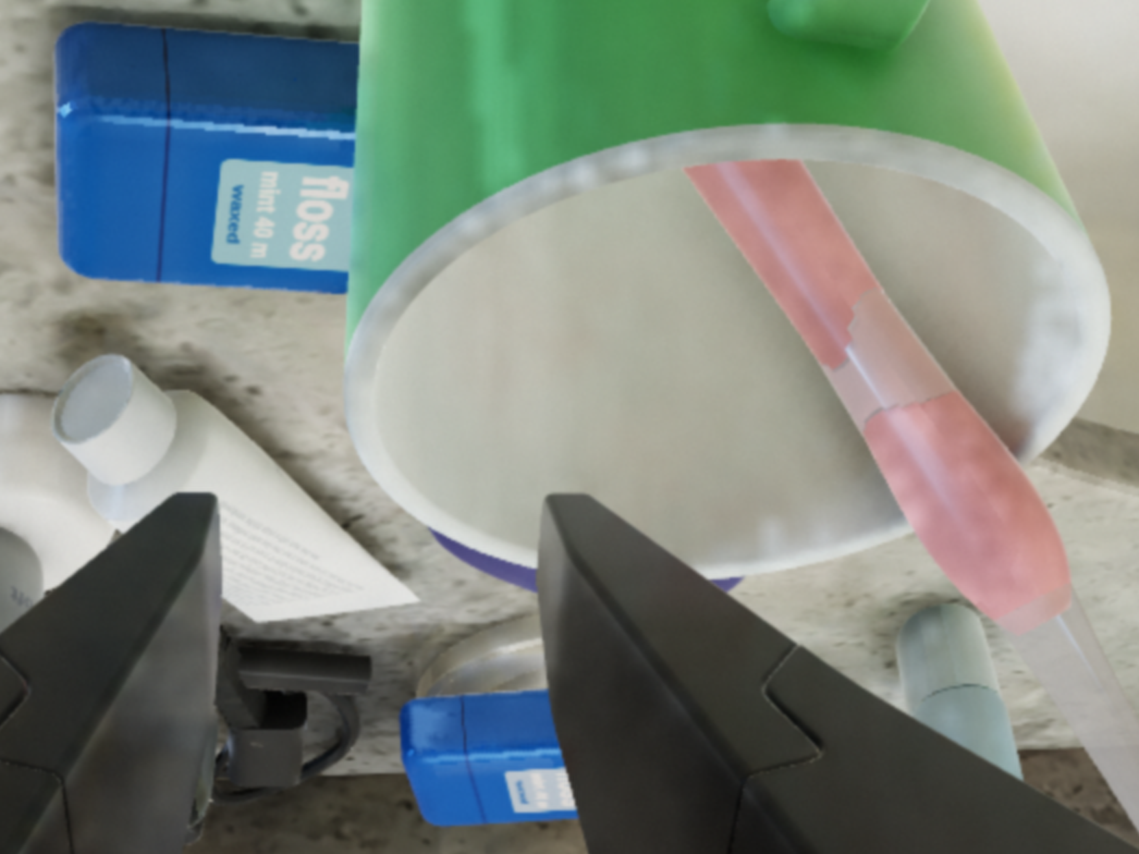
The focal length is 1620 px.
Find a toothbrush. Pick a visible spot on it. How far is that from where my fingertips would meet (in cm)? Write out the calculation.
Where the fingertips would meet: pixel (379, 524), depth ≈ 14.5 cm
Toothbrush: pixel (944, 480), depth ≈ 17.0 cm
Forward = object depth - fingertip depth = 17.0 - 14.5 = 2.5 cm
Right of the fingertips ≈ 6.0 cm
Down from the fingertips ≈ -0.2 cm
Straight-line distance = √(forward² + right² + down²) = √(2.5² + 6.0² + (-0.2)²) = 6.5 cm
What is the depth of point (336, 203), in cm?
24.5
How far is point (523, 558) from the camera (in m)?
0.19
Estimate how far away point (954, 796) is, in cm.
8.8
